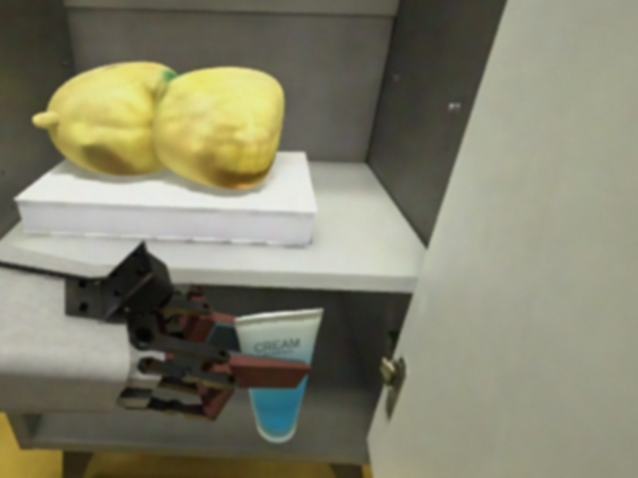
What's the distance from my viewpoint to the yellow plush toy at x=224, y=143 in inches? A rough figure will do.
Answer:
13 inches
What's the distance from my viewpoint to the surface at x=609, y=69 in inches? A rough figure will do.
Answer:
7 inches
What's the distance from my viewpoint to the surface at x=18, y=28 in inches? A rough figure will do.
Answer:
15 inches
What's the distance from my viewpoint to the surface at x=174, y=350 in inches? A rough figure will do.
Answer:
8 inches
